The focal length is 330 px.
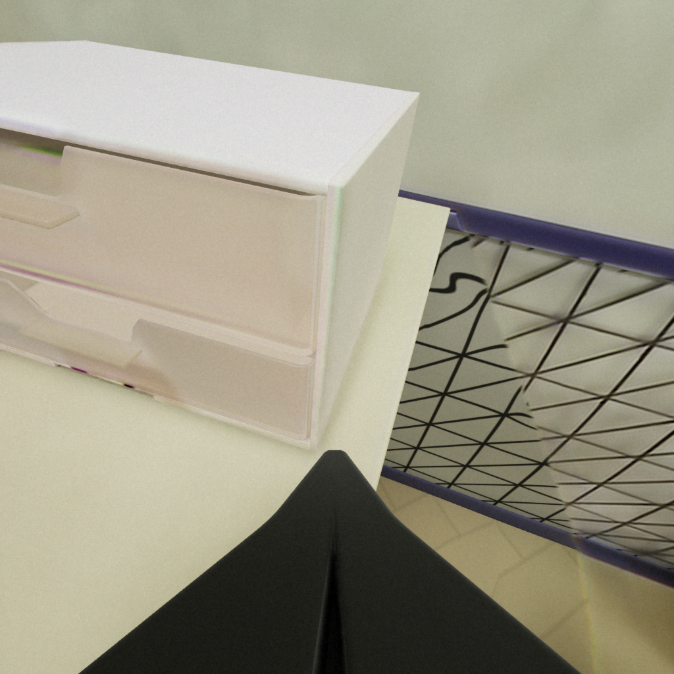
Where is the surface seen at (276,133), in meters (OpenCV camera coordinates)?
(-0.019, -0.063, 0.103)

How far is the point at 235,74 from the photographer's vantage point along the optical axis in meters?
0.179

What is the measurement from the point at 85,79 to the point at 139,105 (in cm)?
4.9

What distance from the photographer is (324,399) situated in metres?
0.141

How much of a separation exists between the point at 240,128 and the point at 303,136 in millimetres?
20

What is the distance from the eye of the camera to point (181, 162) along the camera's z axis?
0.085 m

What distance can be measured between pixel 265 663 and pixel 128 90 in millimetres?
174

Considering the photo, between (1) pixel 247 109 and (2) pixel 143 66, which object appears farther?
(2) pixel 143 66

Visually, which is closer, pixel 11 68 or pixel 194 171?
pixel 194 171

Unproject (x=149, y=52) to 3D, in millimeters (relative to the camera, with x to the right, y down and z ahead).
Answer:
(-117, -177, 208)

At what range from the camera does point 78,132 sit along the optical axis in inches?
3.47

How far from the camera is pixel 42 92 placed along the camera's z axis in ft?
0.372

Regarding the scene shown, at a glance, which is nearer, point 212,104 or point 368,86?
point 212,104

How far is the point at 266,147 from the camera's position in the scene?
92mm

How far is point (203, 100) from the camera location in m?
0.127

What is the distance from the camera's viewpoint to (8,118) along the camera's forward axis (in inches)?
3.60

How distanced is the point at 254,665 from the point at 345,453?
50 millimetres
